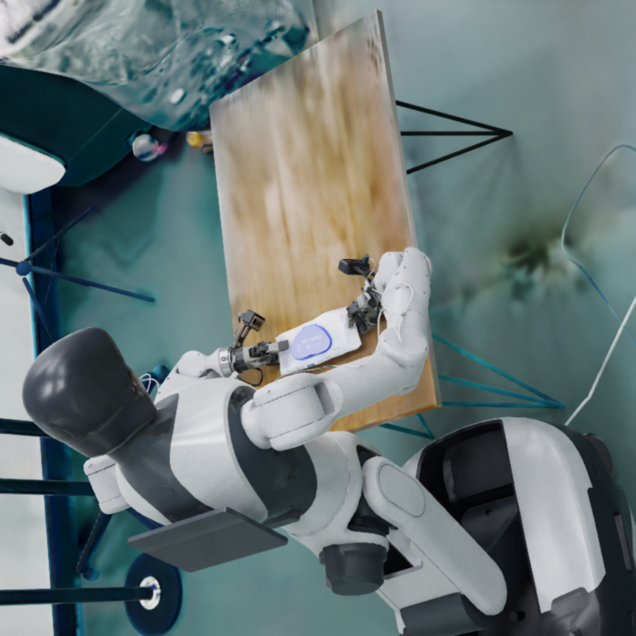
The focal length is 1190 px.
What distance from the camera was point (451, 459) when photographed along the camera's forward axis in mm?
3162

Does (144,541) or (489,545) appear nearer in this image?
(144,541)

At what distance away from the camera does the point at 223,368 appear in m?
2.913

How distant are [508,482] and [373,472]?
0.623m

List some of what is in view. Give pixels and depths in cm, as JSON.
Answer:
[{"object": "white wet wipes pack", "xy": [315, 345], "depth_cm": 281.5}]

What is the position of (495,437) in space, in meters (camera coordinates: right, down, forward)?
(0.461, 0.311, 3.081)

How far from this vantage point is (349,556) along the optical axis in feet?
8.238

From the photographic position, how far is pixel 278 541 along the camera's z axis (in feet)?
7.295

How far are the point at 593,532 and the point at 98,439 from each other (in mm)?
1266

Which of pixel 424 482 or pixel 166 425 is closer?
pixel 166 425

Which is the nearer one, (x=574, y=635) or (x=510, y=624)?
(x=574, y=635)

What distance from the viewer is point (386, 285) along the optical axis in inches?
102.03

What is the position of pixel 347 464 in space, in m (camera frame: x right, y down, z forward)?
(0.062, 0.307, 2.494)

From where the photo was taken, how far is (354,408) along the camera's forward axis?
2237mm

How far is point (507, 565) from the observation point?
9.386ft

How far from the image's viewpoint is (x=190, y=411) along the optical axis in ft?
7.247

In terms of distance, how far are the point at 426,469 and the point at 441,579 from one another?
495 millimetres

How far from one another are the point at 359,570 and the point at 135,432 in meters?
0.638
